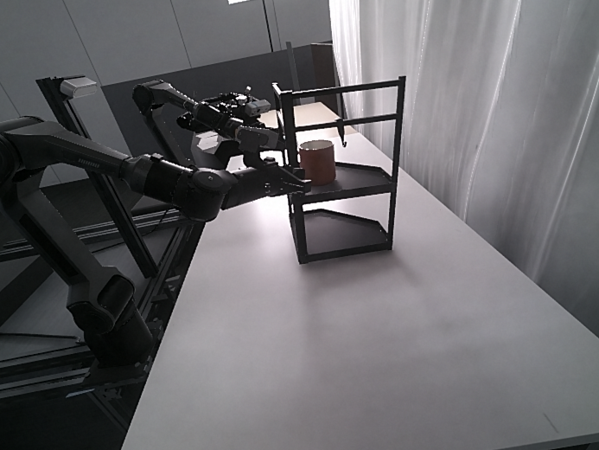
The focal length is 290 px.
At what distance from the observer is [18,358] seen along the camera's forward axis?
2.005ft

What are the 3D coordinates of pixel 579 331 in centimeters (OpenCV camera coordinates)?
(44.6, 16.9, 48.2)

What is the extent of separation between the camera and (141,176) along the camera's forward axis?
0.386 m

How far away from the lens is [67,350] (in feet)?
1.976

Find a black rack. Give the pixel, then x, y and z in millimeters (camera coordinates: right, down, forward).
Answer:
(322, 242), at (60, 45, 756)

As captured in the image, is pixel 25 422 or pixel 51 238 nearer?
pixel 51 238

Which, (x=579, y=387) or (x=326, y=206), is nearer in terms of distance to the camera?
(x=579, y=387)

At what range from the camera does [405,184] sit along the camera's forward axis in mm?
1010

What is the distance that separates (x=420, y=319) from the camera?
21.47 inches

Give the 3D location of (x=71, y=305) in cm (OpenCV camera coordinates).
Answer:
(-36.4, 12.7, 46.1)

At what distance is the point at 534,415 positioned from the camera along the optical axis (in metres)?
0.396

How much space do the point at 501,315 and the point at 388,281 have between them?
0.201 meters

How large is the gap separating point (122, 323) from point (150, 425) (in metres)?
0.170

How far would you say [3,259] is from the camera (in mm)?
1051

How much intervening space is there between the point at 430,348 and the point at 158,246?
84.1cm

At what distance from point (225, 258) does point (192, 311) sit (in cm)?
19.0

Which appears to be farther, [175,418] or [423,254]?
[423,254]

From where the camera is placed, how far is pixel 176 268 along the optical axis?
6.919 feet
